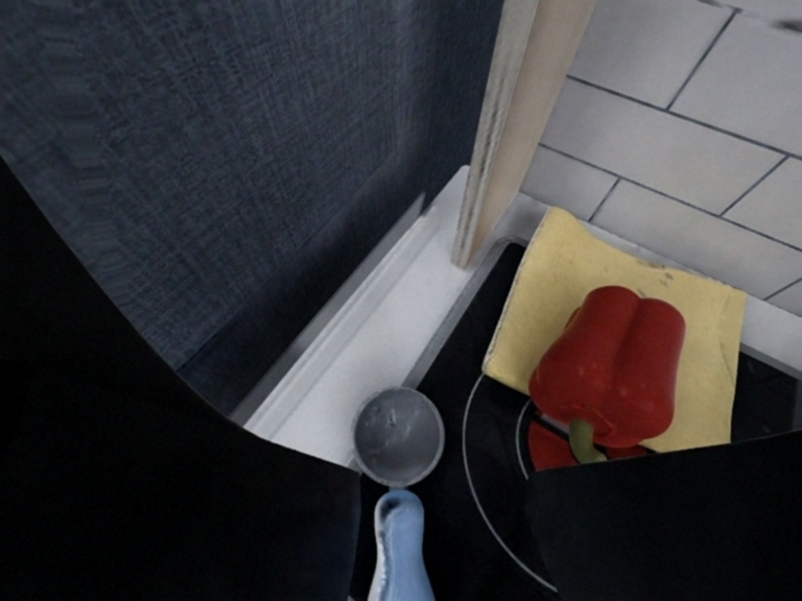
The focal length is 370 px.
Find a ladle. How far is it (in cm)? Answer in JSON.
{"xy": [394, 442], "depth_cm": 15.8}
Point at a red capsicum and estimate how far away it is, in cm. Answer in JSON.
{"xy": [636, 397], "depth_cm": 11.9}
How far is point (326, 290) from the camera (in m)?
0.35
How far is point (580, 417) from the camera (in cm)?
13.4
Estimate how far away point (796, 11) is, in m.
0.12
